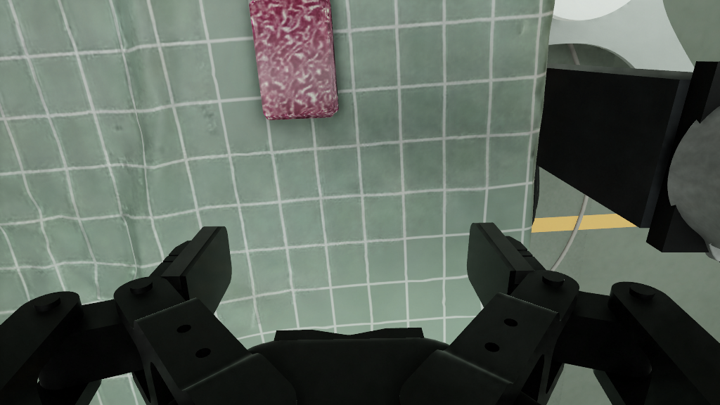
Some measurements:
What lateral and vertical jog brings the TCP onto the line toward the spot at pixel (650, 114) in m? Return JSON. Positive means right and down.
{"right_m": 0.285, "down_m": -0.012}
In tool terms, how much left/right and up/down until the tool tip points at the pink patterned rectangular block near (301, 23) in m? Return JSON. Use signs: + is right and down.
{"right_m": -0.036, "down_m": -0.088}
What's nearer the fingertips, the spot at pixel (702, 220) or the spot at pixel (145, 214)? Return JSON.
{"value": "spot at pixel (145, 214)"}
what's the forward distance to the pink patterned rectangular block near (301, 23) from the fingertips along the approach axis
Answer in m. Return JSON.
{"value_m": 0.207}
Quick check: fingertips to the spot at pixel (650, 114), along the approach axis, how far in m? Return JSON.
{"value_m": 0.249}
